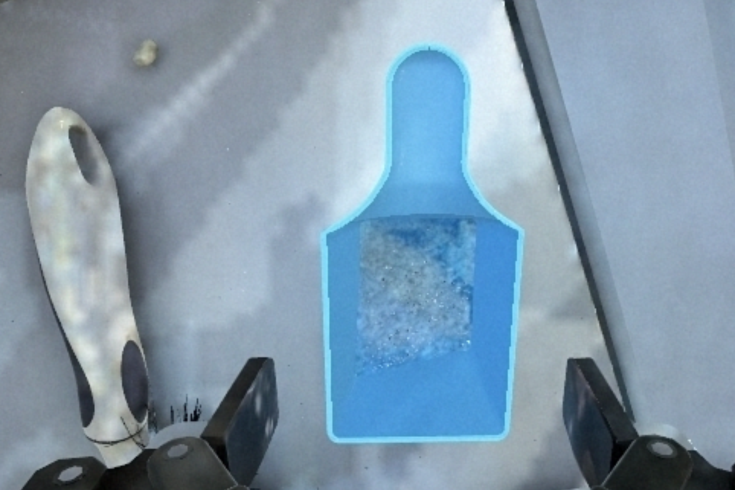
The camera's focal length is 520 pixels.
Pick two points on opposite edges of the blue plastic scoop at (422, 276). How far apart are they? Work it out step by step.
Actual size: about 12.8 cm
Edges: (422, 43), (422, 442)
Size in the image = 442 - 43 = 399 px
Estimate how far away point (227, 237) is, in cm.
19.9
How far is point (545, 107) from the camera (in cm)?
19.1
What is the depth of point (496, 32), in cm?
17.9
